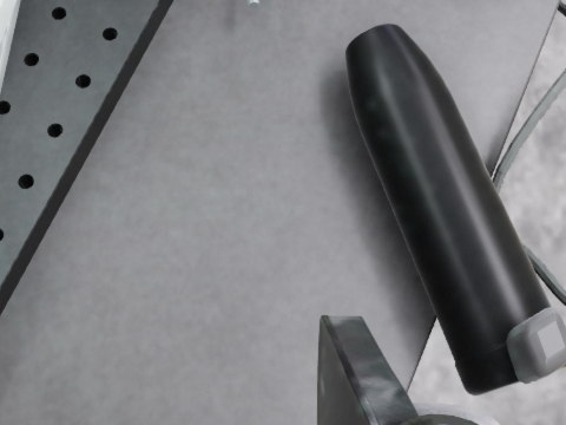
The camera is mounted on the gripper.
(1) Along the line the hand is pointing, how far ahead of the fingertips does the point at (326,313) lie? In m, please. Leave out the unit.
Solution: 0.172
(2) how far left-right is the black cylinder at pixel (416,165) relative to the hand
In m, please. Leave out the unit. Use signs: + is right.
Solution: 0.099
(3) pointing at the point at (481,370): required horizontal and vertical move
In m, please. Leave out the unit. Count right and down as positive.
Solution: 0.116, 0.065
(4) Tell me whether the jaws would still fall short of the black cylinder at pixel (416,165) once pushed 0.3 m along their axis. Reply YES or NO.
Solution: NO
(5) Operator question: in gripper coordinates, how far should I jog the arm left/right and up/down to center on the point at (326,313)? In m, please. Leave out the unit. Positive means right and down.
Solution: 0.068, 0.061
